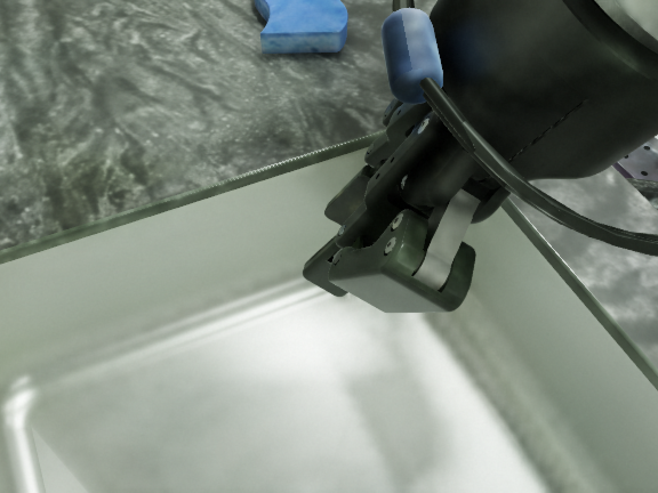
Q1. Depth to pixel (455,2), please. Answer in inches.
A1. 8.4 inches

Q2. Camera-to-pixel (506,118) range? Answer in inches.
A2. 8.1 inches

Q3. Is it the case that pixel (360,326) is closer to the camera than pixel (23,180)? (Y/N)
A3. N

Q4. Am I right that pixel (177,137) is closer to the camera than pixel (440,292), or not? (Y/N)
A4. N

